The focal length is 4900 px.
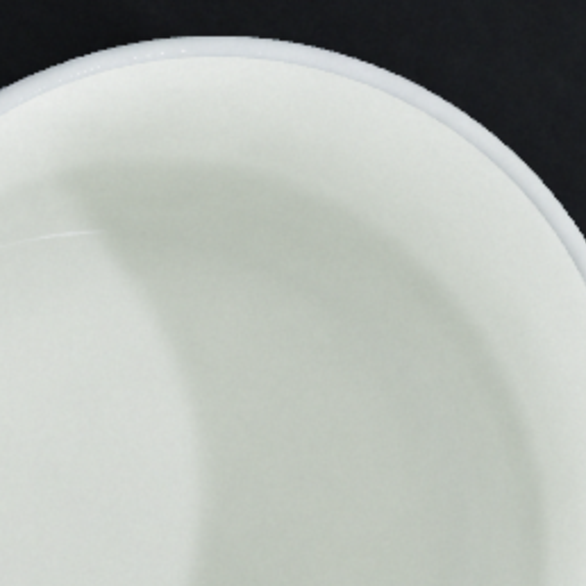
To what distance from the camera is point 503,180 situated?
18.43 inches

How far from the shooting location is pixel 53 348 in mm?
538

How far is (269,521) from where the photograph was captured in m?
0.537

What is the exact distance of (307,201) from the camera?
53.5 cm

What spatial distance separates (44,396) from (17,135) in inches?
1.54

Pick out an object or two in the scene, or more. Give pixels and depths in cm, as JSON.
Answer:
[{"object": "gray mug", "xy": [17, 523], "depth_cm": 53.4}]

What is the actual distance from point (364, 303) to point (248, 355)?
0.55 inches

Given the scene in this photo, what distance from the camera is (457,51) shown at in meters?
0.553

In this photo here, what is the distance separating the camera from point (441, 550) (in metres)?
0.538

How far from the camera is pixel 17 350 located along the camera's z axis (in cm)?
53.7

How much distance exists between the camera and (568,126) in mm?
553

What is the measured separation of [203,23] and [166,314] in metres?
0.035

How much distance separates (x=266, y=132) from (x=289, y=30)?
0.113 ft

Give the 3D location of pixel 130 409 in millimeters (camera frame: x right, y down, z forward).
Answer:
(-18, 13, 537)

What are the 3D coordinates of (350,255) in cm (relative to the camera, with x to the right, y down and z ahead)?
(0.6, -0.4, 53.8)
